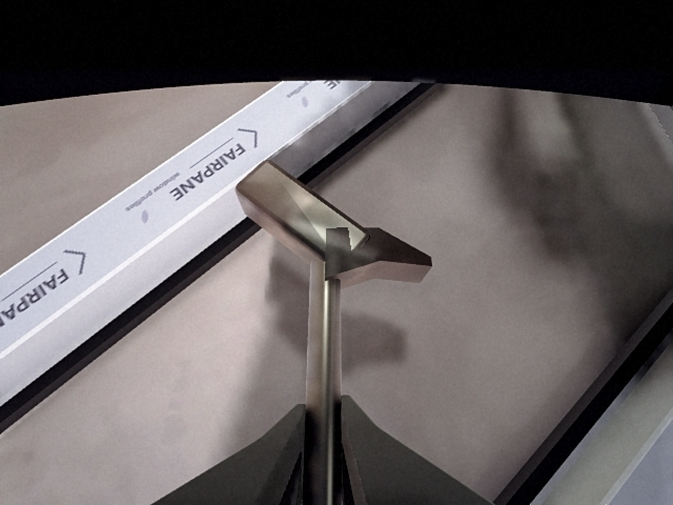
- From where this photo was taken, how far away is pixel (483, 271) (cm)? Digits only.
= 18.9
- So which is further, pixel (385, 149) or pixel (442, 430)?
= pixel (385, 149)
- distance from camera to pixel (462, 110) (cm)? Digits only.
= 22.3
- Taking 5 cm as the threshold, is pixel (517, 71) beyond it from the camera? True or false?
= false
